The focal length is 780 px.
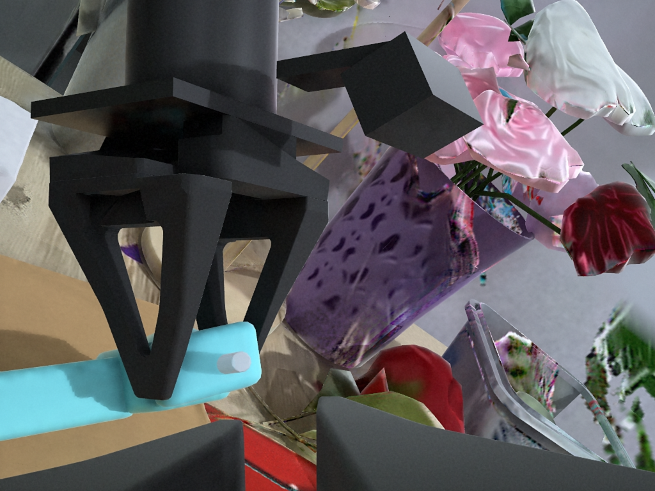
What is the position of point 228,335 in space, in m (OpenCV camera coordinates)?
(-0.036, 0.032, 0.282)

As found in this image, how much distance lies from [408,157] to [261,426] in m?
0.21

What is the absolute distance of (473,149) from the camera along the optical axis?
47.2 cm

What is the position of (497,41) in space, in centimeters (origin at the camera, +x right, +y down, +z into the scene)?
(13.3, -15.9, 61.0)

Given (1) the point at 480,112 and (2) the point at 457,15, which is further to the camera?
(2) the point at 457,15

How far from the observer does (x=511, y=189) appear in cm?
62.3

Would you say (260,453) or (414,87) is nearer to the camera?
(414,87)

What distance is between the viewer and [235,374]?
282 millimetres

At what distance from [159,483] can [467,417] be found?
1.764ft

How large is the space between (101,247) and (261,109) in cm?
7.4

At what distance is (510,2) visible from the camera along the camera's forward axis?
0.51 meters

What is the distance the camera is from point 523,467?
34 millimetres

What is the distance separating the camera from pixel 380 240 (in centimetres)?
56.5

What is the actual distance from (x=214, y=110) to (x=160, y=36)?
1.59 inches

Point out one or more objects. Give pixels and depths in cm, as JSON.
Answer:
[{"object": "red artificial roses", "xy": [419, 379], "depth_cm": 55.3}]

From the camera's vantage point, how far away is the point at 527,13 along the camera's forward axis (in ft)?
1.69

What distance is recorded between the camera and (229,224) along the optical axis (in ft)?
1.04
